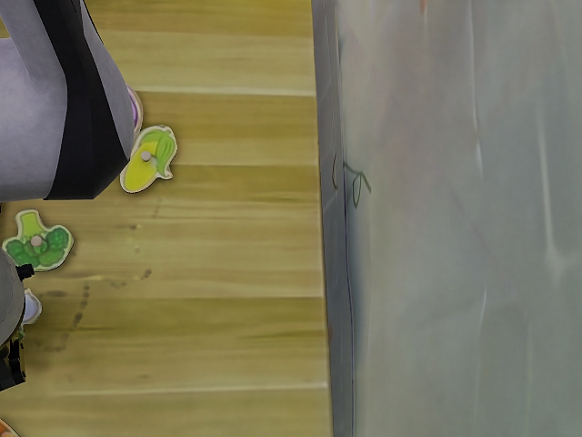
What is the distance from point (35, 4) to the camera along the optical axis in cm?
34.7

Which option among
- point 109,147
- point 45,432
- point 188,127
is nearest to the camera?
point 109,147

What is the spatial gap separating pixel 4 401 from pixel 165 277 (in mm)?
189

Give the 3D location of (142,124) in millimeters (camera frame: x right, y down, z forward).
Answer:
(-157, -100, 789)

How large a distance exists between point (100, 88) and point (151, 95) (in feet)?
1.306

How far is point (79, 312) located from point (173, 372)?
0.109 m

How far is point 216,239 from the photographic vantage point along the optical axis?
771mm

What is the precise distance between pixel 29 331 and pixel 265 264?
0.240 metres

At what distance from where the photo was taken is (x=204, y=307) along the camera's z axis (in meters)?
0.751

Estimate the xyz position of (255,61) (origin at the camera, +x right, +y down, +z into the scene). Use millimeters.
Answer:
(-40, -174, 828)

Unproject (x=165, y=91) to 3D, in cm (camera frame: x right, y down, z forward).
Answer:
(-13.4, -13.6, 80.3)

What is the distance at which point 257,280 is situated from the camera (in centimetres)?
76.7

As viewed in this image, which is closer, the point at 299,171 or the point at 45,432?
the point at 45,432

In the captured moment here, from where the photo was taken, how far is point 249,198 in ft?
2.584

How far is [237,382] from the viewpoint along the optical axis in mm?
738

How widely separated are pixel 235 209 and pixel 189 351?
0.153 m

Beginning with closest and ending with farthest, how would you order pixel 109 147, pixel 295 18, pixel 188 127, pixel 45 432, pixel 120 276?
pixel 109 147 < pixel 45 432 < pixel 120 276 < pixel 188 127 < pixel 295 18

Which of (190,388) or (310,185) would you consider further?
(310,185)

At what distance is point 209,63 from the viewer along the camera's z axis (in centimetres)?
81.9

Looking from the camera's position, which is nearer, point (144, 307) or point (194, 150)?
point (144, 307)

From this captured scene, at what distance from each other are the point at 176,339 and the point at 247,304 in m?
0.079

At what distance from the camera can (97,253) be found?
0.748 m

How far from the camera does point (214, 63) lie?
820mm
